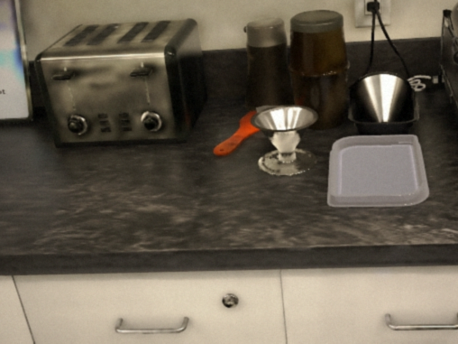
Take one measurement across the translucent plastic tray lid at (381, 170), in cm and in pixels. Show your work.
Real size ≈ 15.1 cm
Edges: (329, 170), (425, 170)
Size in the image = 425 - 329 = 96 px
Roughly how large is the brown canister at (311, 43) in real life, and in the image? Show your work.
Real size ≈ 10.0 cm
Edges: (290, 43), (345, 43)
Size in the image = 345 - 290 = 55 px
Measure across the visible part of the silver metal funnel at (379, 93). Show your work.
Real size ≈ 9.7 cm
Edges: (358, 79), (401, 109)
Size in the image = sqrt((401 - 358)^2 + (109 - 79)^2) = 52 px
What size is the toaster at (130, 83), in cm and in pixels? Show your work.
Real size ≈ 32.8 cm
Edges: (40, 89), (205, 79)
Size in the image = sqrt((205 - 40)^2 + (89 - 79)^2) = 165 px
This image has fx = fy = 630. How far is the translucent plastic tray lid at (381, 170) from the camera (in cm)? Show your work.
Depth = focal length * real size / size in the image = 630 * 15.1 / 96 = 99.1 cm
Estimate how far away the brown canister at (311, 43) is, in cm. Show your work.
Depth = focal length * real size / size in the image = 630 * 10.0 / 55 = 114.5 cm
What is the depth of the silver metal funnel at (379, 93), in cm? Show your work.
Depth = focal length * real size / size in the image = 630 * 9.7 / 52 = 117.5 cm
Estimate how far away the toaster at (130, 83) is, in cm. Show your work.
Depth = focal length * real size / size in the image = 630 * 32.8 / 165 = 125.2 cm
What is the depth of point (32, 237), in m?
0.936
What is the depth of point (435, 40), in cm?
130.9
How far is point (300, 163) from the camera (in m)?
1.071
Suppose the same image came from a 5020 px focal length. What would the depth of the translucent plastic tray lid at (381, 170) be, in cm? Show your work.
Depth = focal length * real size / size in the image = 5020 * 15.1 / 96 = 789.6 cm
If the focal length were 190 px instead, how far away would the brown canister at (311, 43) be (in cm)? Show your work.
Depth = focal length * real size / size in the image = 190 * 10.0 / 55 = 34.5 cm
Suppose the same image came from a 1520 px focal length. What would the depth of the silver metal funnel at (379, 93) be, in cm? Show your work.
Depth = focal length * real size / size in the image = 1520 * 9.7 / 52 = 283.5 cm
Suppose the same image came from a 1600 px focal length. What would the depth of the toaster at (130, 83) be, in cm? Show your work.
Depth = focal length * real size / size in the image = 1600 * 32.8 / 165 = 318.1 cm
